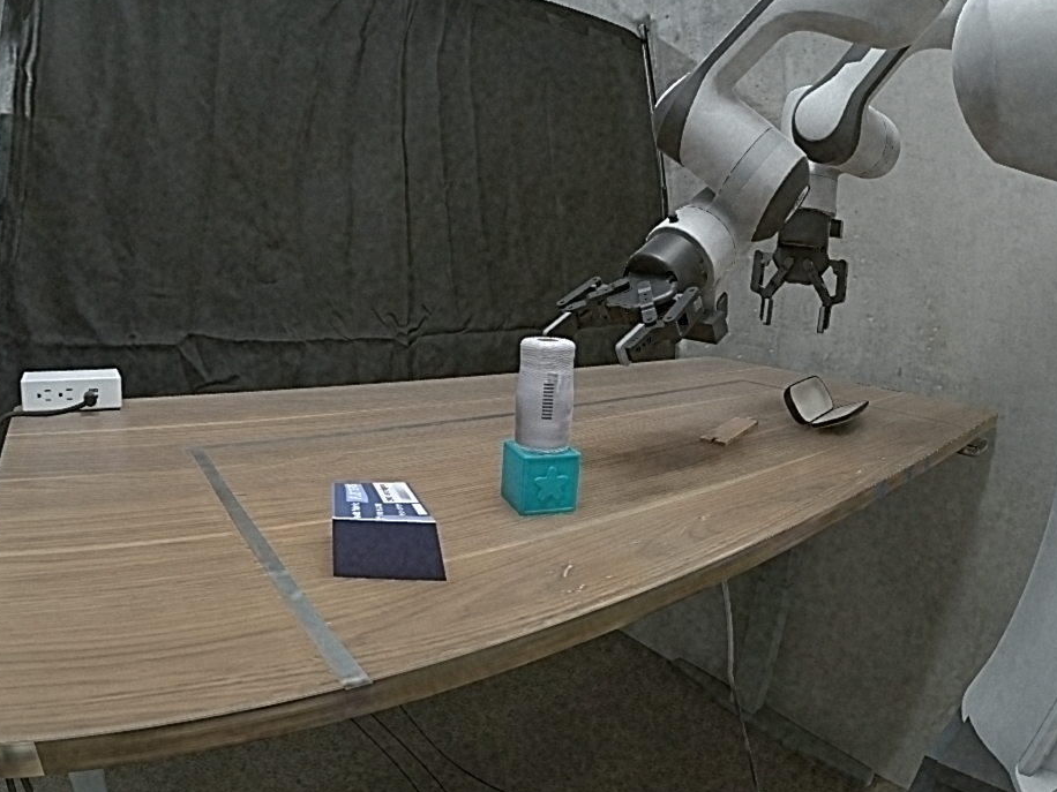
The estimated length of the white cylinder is 99 millimeters.
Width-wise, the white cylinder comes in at 50 millimeters.
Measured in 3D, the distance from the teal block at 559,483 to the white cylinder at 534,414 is 66 millimeters.
